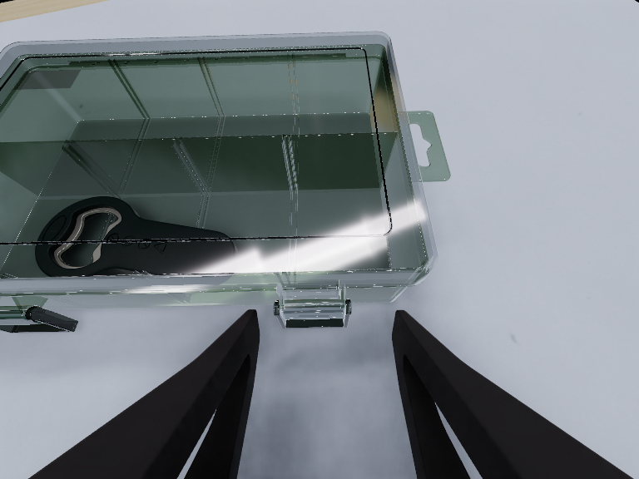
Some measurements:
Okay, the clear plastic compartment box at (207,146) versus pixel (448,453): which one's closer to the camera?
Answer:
pixel (448,453)
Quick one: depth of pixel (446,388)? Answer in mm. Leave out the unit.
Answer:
65
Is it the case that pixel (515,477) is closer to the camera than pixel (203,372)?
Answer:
Yes.
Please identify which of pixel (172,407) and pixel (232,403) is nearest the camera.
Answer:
pixel (172,407)
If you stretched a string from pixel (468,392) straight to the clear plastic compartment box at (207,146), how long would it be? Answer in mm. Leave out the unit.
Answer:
115
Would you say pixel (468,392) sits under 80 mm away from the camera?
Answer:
Yes.
